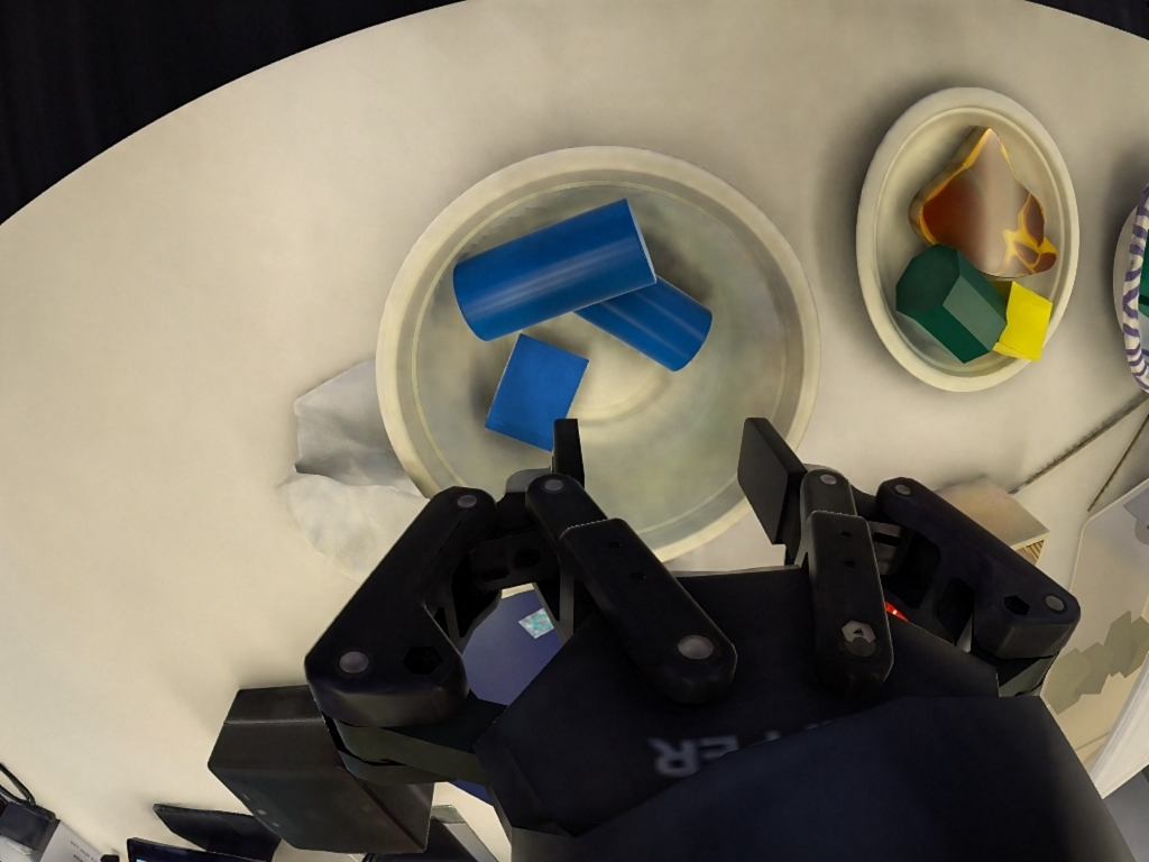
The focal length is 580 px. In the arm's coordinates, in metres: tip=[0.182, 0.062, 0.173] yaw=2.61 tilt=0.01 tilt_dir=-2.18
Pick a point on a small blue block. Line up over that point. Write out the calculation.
Small blue block: at (534, 386)
Where the gripper would land: (629, 363)
Error right in the image ≈ -0.039 m
Error up in the image ≈ -0.004 m
Image right, in the arm's axes = (cos(yaw), sin(yaw)) = (cos(2.61), sin(2.61)) = (-0.862, 0.507)
Image up, in the arm's axes = (-sin(yaw), cos(yaw)) = (-0.507, -0.862)
Move = error right * image right + error up * image up = -0.039 * (-0.862, 0.507) + (-0.004) * (-0.507, -0.862) = (0.036, -0.016) m
Goal = tip + move = (0.182, 0.062) + (0.036, -0.016) = (0.218, 0.046) m
Length of the move = sqrt(0.036^2 + (-0.016)^2) = 0.039 m
Lined up before moving (within 0.02 m)? 0.039 >= 0.02, so no
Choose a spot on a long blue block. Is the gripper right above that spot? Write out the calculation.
Long blue block: at (573, 256)
Where the gripper would land: (629, 363)
Error right in the image ≈ -0.026 m
Error up in the image ≈ 0.053 m
Image right, in the arm's axes = (cos(yaw), sin(yaw)) = (cos(2.61), sin(2.61)) = (-0.862, 0.507)
Image up, in the arm's axes = (-sin(yaw), cos(yaw)) = (-0.507, -0.862)
Move = error right * image right + error up * image up = -0.026 * (-0.862, 0.507) + 0.053 * (-0.507, -0.862) = (-0.004, -0.059) m
Goal = tip + move = (0.182, 0.062) + (-0.004, -0.059) = (0.178, 0.003) m
Length of the move = sqrt((-0.004)^2 + (-0.059)^2) = 0.059 m
Lined up (within 0.02 m)? 0.059 >= 0.02, so no
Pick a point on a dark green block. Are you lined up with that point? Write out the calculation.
Dark green block: at (945, 281)
Where the gripper would land: (629, 363)
Error right in the image ≈ 0.130 m
Error up in the image ≈ 0.051 m
Image right, in the arm's axes = (cos(yaw), sin(yaw)) = (cos(2.61), sin(2.61)) = (-0.862, 0.507)
Image up, in the arm's axes = (-sin(yaw), cos(yaw)) = (-0.507, -0.862)
Move = error right * image right + error up * image up = 0.130 * (-0.862, 0.507) + 0.051 * (-0.507, -0.862) = (-0.138, 0.022) m
Goal = tip + move = (0.182, 0.062) + (-0.138, 0.022) = (0.044, 0.084) m
Length of the move = sqrt((-0.138)^2 + 0.022^2) = 0.140 m
Lined up (within 0.02 m)? 0.140 >= 0.02, so no
